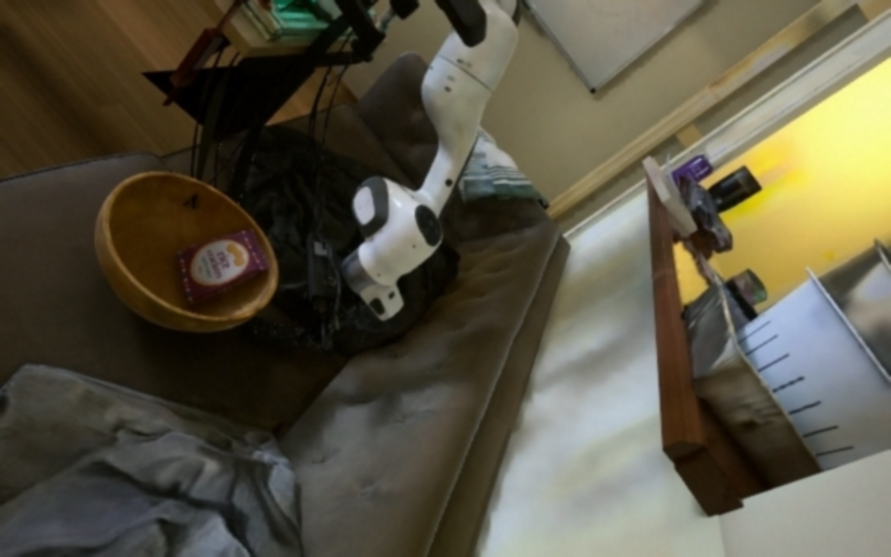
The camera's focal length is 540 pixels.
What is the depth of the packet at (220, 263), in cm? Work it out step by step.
True size ≈ 13.9 cm
Endpoints: (181, 279), (260, 248)
Size in the image = sqrt((260 - 181)^2 + (279 - 248)^2) = 85 px
Depth = focal length * true size / size in the image = 540 * 13.9 / 85 = 88.3 cm
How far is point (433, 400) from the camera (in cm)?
89.0
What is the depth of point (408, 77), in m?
1.67
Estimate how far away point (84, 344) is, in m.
0.77
